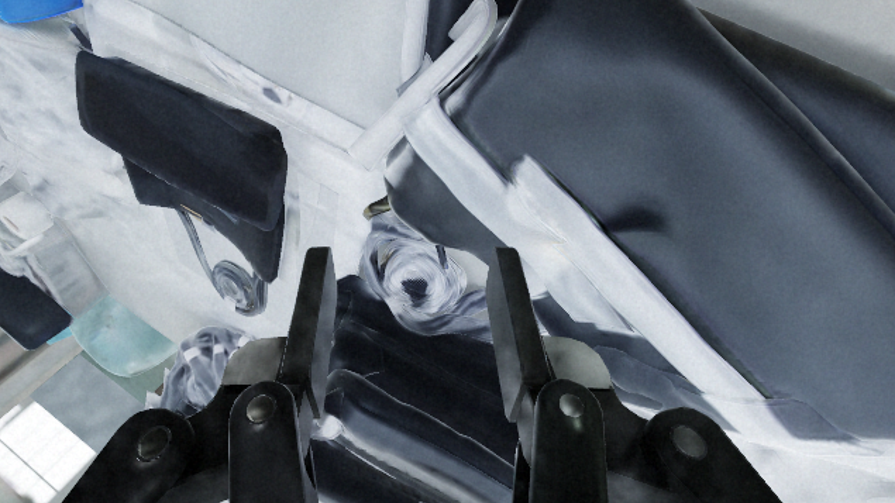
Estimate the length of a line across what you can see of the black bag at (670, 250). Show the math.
Actual size ≈ 32.8 cm
Edge pixels: (450, 31), (859, 439)
Size in pixels = sqrt((859 - 450)^2 + (439 - 31)^2) = 578 px
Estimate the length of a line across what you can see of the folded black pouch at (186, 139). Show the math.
Actual size ≈ 37.0 cm
Edge pixels: (116, 56), (297, 271)
Size in pixels = sqrt((297 - 116)^2 + (271 - 56)^2) = 281 px
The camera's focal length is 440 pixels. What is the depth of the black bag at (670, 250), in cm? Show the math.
Depth = focal length * actual size / size in pixels = 440 * 32.8 / 578 = 25.0 cm
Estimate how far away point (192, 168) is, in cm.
54.0
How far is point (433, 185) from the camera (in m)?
0.341
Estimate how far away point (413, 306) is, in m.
0.531
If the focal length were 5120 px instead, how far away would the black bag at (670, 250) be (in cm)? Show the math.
Depth = focal length * actual size / size in pixels = 5120 * 32.8 / 578 = 290.5 cm
